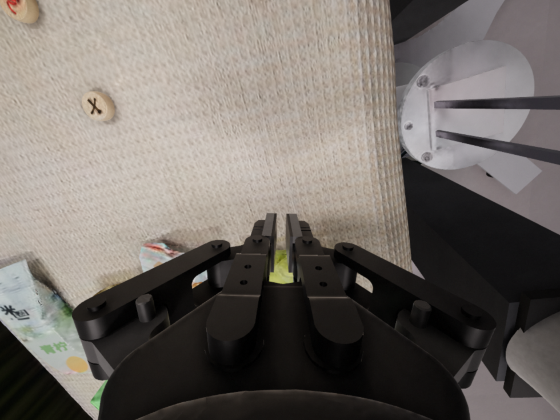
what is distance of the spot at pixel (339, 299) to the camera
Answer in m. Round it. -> 0.07
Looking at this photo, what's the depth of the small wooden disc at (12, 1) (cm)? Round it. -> 19
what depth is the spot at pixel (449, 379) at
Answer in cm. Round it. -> 5
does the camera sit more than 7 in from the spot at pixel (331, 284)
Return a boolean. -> False
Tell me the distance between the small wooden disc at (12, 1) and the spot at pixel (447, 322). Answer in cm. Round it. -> 35
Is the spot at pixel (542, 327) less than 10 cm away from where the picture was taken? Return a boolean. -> False
